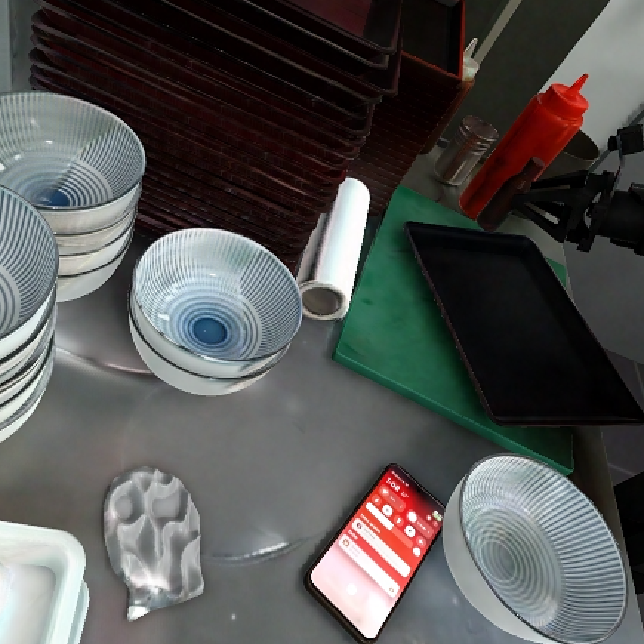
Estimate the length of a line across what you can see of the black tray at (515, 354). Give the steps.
Real size: about 31.7 cm
Edge pixels: (445, 225), (573, 426)
Size in pixels = sqrt((573 - 445)^2 + (426 - 225)^2) = 238 px
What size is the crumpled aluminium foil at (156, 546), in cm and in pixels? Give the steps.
Real size: about 10.9 cm
Edge pixels: (133, 471), (174, 603)
Size in pixels = sqrt((174 - 133)^2 + (603 - 471)^2) = 138 px
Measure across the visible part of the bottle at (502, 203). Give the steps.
Real size: about 8.7 cm
Edge pixels: (482, 229), (526, 174)
Size in pixels = sqrt((526 - 482)^2 + (229 - 174)^2) = 70 px
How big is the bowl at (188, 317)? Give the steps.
Real size: about 15.6 cm
Edge pixels: (136, 263), (291, 341)
Size in pixels = sqrt((291 - 136)^2 + (341 - 263)^2) = 174 px
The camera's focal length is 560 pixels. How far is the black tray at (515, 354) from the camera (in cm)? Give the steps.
Depth = focal length * real size / size in pixels = 560 * 31.7 / 238 = 74.6 cm
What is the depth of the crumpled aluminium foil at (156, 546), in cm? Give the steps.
Depth = focal length * real size / size in pixels = 560 * 10.9 / 138 = 44.2 cm
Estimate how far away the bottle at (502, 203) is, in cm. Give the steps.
Depth = focal length * real size / size in pixels = 560 * 8.7 / 70 = 69.6 cm
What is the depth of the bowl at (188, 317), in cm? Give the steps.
Depth = focal length * real size / size in pixels = 560 * 15.6 / 174 = 50.2 cm
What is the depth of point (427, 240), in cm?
80.2
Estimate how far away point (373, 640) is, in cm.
45.8
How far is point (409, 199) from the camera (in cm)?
86.8
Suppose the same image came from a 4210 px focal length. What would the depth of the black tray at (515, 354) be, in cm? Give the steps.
Depth = focal length * real size / size in pixels = 4210 * 31.7 / 238 = 560.7 cm
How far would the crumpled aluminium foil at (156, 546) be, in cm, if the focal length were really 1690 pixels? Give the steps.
Depth = focal length * real size / size in pixels = 1690 * 10.9 / 138 = 133.5 cm
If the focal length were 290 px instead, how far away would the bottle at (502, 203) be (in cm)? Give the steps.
Depth = focal length * real size / size in pixels = 290 * 8.7 / 70 = 36.0 cm
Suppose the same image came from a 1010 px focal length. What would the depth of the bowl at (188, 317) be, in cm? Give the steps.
Depth = focal length * real size / size in pixels = 1010 * 15.6 / 174 = 90.6 cm
